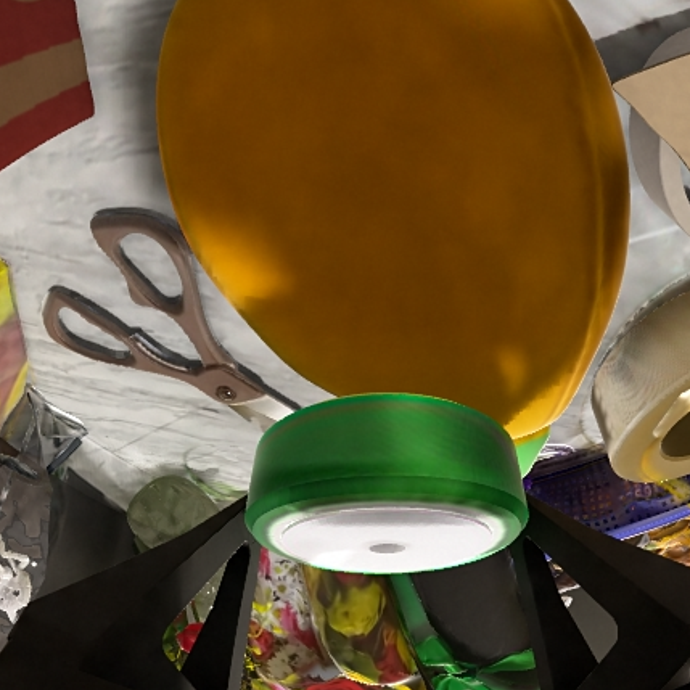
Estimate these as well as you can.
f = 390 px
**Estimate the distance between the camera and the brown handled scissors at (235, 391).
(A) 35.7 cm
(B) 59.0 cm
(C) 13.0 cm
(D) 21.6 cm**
(D) 21.6 cm

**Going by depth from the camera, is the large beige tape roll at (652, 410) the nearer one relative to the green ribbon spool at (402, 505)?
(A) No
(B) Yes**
(A) No

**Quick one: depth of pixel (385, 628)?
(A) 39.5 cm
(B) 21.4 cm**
(B) 21.4 cm

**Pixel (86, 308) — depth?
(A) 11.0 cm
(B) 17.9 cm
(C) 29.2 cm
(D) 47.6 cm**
(B) 17.9 cm

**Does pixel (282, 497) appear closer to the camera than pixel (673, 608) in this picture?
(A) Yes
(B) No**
(B) No

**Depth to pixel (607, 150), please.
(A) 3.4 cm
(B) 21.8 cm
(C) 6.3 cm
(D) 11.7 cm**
(C) 6.3 cm

